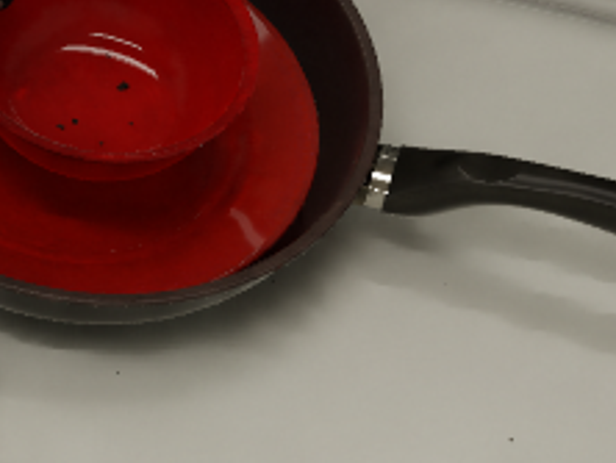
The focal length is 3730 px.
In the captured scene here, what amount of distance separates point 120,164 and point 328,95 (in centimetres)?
17.1

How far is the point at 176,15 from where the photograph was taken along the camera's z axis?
6.506 ft

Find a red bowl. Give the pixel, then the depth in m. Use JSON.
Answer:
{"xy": [134, 34], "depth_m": 1.992}

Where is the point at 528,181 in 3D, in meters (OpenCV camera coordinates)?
(0.114, -0.026, 1.925)

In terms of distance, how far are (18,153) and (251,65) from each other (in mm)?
137

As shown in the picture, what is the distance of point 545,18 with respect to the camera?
210.7cm

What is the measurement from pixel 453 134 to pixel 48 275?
26.4cm

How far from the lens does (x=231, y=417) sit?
1.896 m

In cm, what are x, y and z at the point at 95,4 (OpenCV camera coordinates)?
(-11.3, -12.2, 199.0)

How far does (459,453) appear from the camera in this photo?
190.7cm

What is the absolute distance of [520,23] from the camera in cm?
210.1

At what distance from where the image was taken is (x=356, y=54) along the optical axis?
1996 millimetres

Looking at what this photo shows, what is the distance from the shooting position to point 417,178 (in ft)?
6.361

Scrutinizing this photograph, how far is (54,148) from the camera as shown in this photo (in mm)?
1871

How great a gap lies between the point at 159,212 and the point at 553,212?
20.7 cm
